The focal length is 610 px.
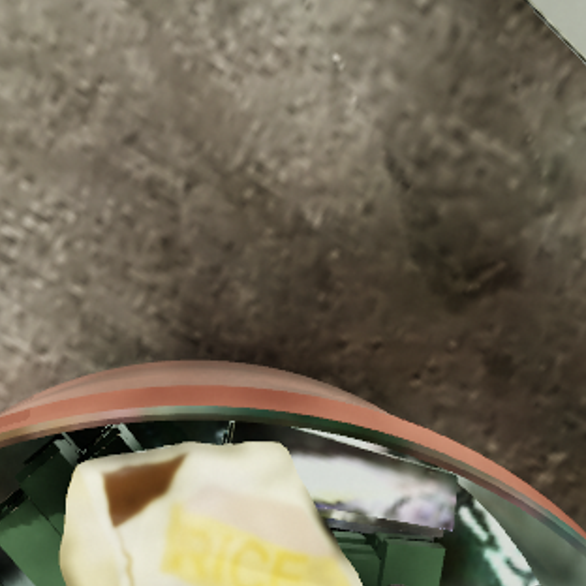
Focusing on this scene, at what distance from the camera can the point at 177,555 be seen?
0.089m

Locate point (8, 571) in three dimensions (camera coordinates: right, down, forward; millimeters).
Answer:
(-71, 70, 130)

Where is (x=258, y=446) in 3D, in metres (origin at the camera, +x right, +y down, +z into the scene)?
(-0.006, 0.027, 0.099)

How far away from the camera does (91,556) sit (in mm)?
85

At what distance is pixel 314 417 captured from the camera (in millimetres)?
98

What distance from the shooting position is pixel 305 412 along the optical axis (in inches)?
4.02

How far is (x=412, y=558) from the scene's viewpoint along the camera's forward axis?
12.5 cm

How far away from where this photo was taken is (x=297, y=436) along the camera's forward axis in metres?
0.127

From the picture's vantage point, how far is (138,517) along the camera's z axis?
9.0cm

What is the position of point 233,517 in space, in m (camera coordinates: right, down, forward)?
(-0.010, 0.038, 0.094)

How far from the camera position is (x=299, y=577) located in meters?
0.093

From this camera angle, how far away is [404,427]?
0.109 metres
